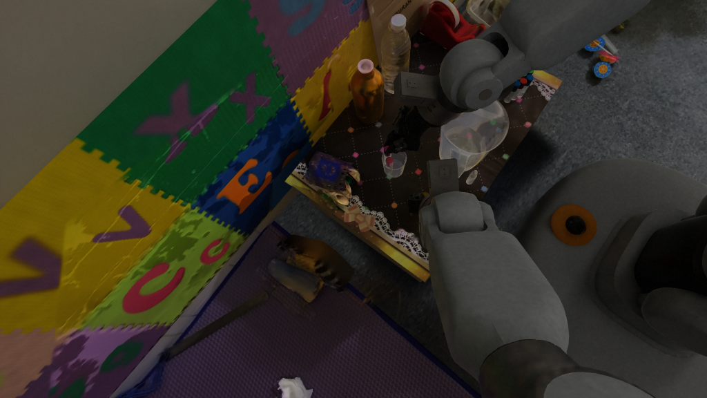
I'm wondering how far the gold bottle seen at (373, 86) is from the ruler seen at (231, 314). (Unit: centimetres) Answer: 75.8
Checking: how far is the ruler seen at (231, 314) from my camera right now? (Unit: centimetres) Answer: 109.0
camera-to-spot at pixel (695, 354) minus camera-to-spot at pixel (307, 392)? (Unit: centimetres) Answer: -27.4
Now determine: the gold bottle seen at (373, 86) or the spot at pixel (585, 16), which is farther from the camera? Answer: gold bottle seen at (373, 86)
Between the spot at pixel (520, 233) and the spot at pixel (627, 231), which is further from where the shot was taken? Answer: spot at pixel (520, 233)
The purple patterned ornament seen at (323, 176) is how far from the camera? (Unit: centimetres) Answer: 88.6
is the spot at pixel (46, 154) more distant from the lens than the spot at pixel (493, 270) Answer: yes
